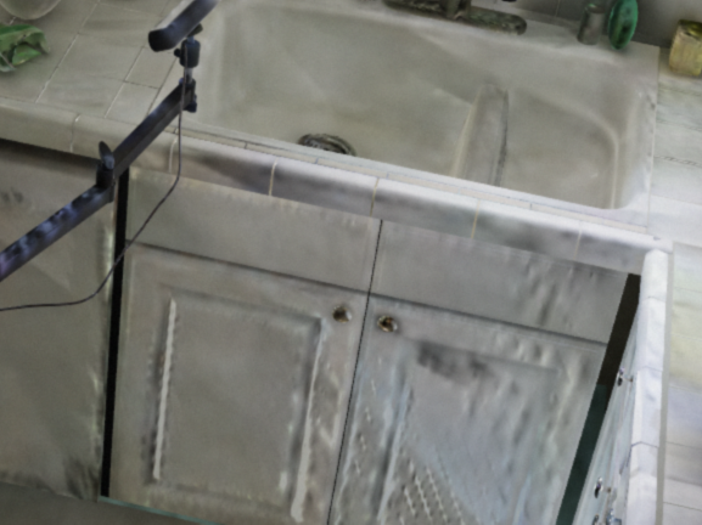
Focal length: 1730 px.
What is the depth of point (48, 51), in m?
2.784
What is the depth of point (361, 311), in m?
2.764
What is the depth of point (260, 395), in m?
2.904
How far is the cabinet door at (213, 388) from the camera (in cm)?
293.5
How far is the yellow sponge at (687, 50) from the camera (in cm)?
308.3
